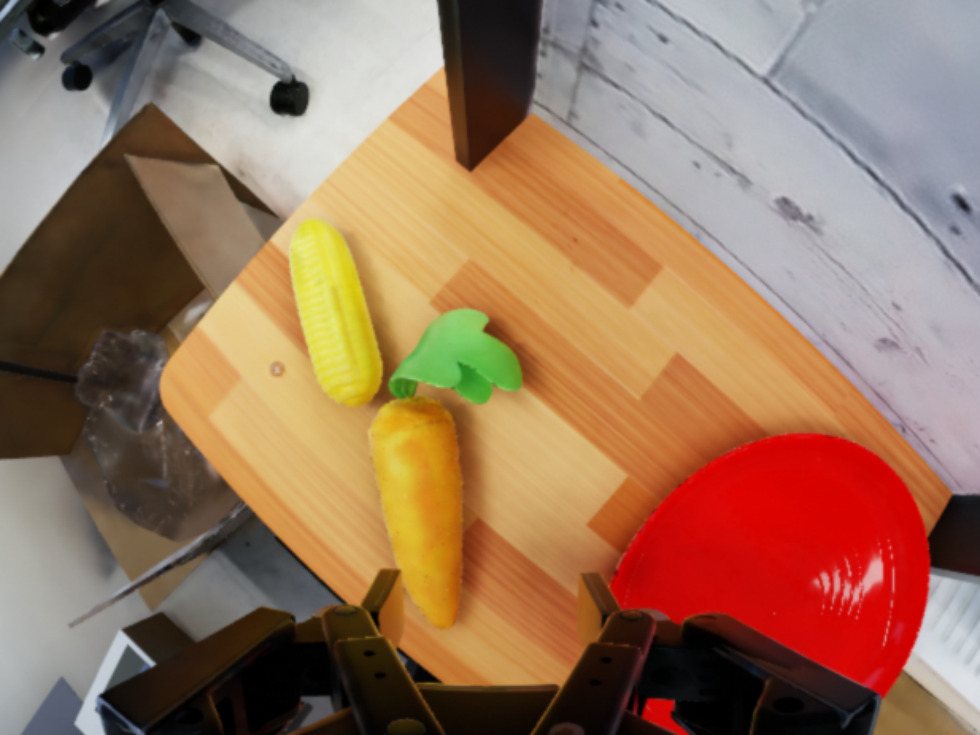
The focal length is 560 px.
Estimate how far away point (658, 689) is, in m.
0.109
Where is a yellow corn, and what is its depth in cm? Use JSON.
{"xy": [340, 350], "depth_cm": 23.0}
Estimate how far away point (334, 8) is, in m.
0.994
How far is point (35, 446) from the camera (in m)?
0.717
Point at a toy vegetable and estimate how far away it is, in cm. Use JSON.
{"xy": [423, 453], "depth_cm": 21.6}
